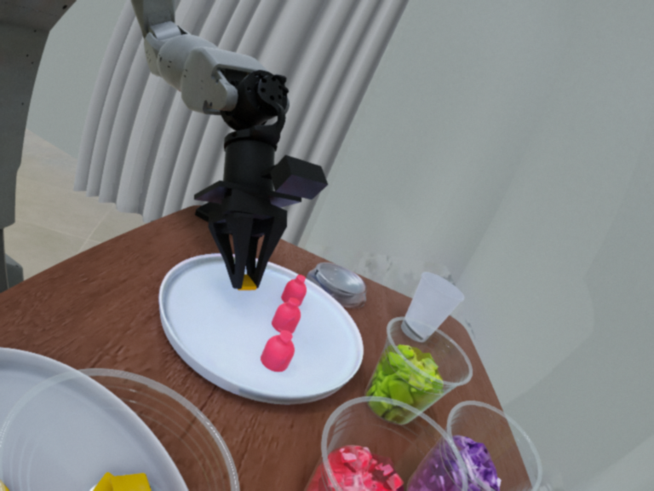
Judging by eye, the white container seen at (x=431, y=306) is 0.431 meters from the camera.
Of the two, the spot at pixel (x=223, y=372) and the spot at pixel (x=186, y=296), the one nearest the camera is the spot at pixel (x=223, y=372).
The distance between the lens and the small pink bottle seen at (x=278, y=354) is 0.266 meters.
The range from the camera to the spot at pixel (x=241, y=122) is 0.346 meters.
The z-distance from the camera to the spot at pixel (x=236, y=55) is 0.372 meters.
The spot at pixel (x=256, y=213) appears at a camera distance of 0.307 meters.
Looking through the camera, the spot at pixel (x=12, y=90) is about 0.298 meters away.
